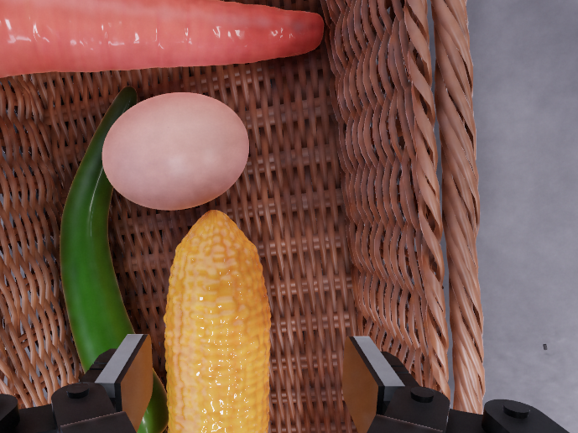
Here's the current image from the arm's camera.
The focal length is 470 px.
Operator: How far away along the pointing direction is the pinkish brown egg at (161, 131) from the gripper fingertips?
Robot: 3 centimetres
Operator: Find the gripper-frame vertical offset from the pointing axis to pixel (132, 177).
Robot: 6 centimetres up
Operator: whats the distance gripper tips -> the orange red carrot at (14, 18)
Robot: 14 centimetres
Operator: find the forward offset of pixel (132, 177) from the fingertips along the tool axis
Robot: 3 centimetres
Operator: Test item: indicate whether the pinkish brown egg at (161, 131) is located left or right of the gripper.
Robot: left
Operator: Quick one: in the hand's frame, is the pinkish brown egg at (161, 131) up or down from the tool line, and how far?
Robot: 7 centimetres up
